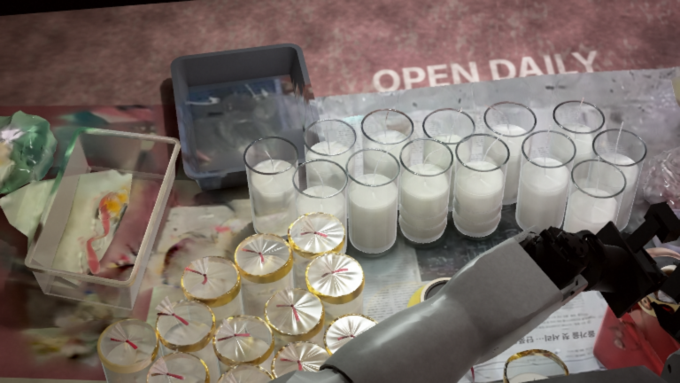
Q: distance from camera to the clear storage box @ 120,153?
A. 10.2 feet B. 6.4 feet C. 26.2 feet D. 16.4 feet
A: B
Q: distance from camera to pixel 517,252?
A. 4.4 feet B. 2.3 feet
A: A
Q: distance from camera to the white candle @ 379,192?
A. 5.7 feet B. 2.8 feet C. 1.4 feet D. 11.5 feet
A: A
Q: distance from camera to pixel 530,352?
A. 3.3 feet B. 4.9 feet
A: B
